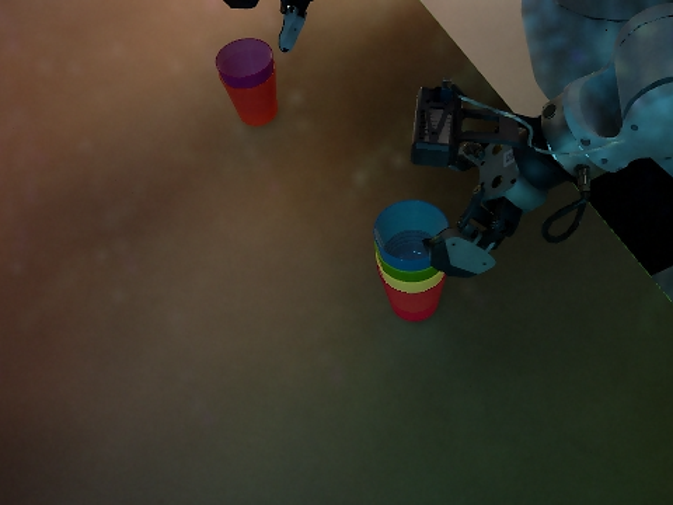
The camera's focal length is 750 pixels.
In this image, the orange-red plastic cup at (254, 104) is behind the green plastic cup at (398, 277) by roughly 25.2 centimeters.
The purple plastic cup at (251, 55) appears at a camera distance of 104.7 centimeters.
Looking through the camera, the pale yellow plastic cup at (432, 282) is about 79.2 centimeters away.
